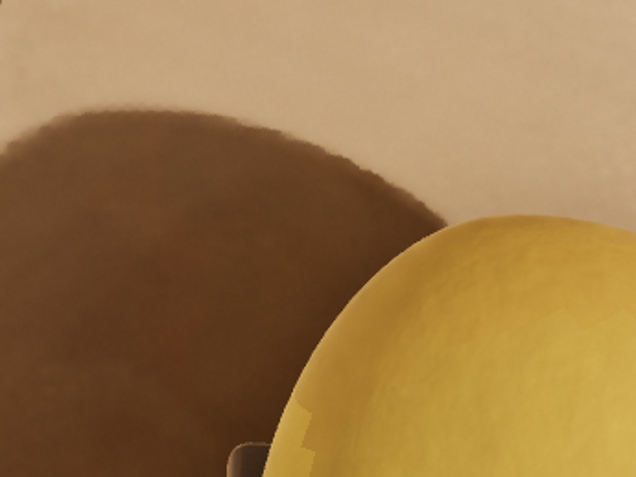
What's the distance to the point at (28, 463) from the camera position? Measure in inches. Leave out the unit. 7.7
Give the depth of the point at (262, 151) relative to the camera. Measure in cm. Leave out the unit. 18.6
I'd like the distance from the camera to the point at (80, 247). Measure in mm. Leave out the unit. 188
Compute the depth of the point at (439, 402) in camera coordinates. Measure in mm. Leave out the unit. 133
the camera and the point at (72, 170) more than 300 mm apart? no
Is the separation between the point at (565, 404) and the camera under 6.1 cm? no
